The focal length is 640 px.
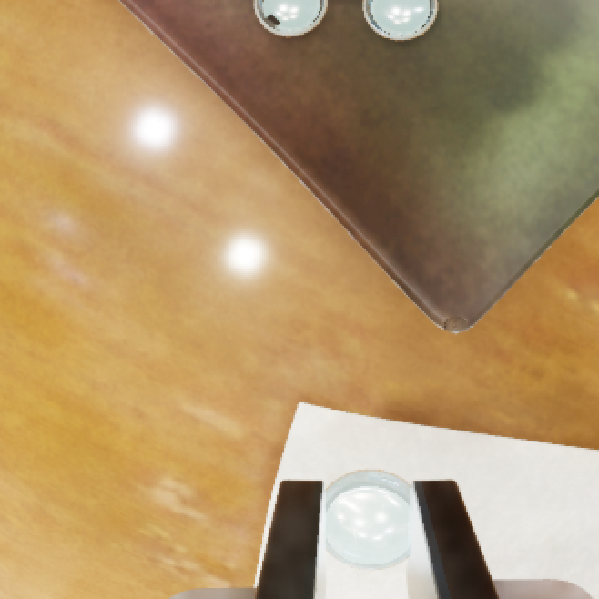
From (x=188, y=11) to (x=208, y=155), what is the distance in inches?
1.61

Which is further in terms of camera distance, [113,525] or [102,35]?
[113,525]

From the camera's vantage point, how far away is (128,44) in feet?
0.542

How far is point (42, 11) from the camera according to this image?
16.4 cm

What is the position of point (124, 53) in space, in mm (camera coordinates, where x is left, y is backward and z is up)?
(50, -166, 68)

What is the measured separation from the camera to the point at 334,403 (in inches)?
7.38

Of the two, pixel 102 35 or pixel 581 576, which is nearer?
pixel 102 35

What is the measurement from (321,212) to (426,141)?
40 mm

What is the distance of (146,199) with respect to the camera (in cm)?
17.6

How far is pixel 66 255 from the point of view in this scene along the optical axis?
18.4 centimetres

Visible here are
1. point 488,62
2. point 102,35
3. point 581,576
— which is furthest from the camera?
point 581,576

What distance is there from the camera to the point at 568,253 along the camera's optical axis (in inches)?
6.65

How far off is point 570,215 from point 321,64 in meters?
0.070

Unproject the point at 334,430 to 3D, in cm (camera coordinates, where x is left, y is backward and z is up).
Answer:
(-1.0, -18.8, -3.9)

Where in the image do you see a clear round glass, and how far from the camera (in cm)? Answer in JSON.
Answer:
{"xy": [379, 534], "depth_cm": 9.6}

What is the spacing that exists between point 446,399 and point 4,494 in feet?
0.526

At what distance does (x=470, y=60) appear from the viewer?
0.463 ft

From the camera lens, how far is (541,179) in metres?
0.137
